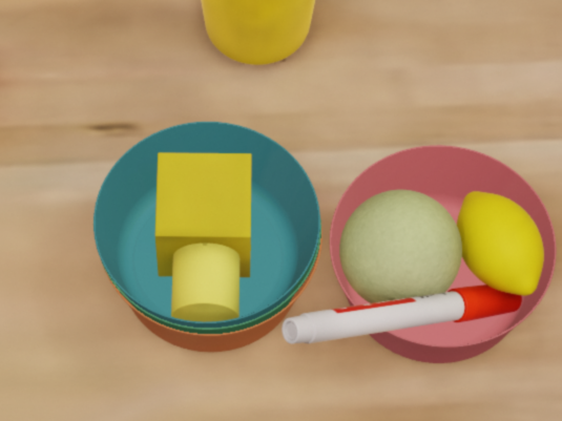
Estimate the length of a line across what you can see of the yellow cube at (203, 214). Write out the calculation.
True span ≈ 5.0 cm
Edge pixels: (155, 214), (250, 215)
Span in pixels = √((250 − 155)² + (215 − 214)²) = 95 px
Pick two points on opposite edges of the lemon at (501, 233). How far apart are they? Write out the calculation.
True span ≈ 4.7 cm
Edge pixels: (489, 286), (510, 200)
Span in pixels = √((510 − 489)² + (286 − 200)²) = 89 px
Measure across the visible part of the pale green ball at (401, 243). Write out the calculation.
True span ≈ 6.4 cm
Edge pixels: (339, 252), (460, 235)
Span in pixels = √((460 − 339)² + (252 − 235)²) = 122 px
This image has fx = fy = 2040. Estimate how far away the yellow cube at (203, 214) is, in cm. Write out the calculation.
Distance = focal length × true span / span in pixels = 2040 × 5.0 / 95 = 107.4 cm
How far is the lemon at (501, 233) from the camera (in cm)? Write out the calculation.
Distance = focal length × true span / span in pixels = 2040 × 4.7 / 89 = 107.7 cm
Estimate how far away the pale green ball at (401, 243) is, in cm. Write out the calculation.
Distance = focal length × true span / span in pixels = 2040 × 6.4 / 122 = 107.0 cm
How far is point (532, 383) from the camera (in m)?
1.096
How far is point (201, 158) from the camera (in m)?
1.083
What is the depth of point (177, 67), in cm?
119.1
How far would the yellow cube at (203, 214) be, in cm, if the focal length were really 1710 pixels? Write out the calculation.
Distance = focal length × true span / span in pixels = 1710 × 5.0 / 95 = 90.0 cm
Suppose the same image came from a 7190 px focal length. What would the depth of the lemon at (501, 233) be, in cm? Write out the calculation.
Distance = focal length × true span / span in pixels = 7190 × 4.7 / 89 = 379.7 cm
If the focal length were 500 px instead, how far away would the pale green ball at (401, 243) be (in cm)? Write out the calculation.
Distance = focal length × true span / span in pixels = 500 × 6.4 / 122 = 26.2 cm
